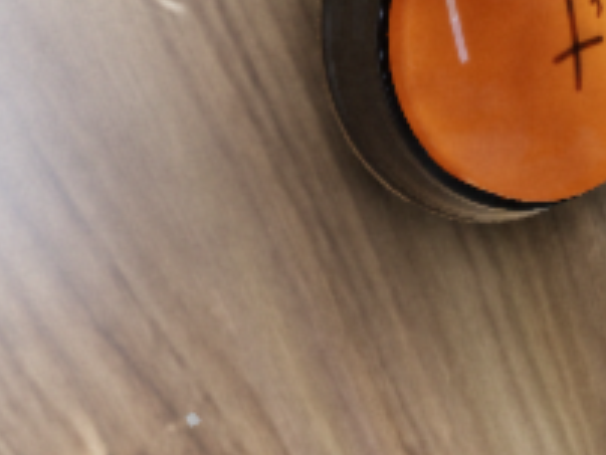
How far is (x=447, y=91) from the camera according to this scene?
7.32 inches

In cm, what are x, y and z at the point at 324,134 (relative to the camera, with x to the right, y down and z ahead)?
(0.6, -2.2, 21.9)

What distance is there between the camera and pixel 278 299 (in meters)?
0.223

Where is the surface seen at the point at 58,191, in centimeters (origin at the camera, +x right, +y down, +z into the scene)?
(-4.9, -0.7, 20.6)

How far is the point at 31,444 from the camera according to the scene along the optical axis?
214mm

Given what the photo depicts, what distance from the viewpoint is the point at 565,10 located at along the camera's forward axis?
0.604 feet

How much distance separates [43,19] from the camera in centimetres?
19.9

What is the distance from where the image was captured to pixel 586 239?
0.244m

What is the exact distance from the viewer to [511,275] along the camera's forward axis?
9.45 inches

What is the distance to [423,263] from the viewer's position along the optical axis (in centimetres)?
23.2

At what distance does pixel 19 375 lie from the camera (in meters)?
0.211

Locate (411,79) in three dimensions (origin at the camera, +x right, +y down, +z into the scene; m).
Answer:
(0.023, -0.030, 0.187)
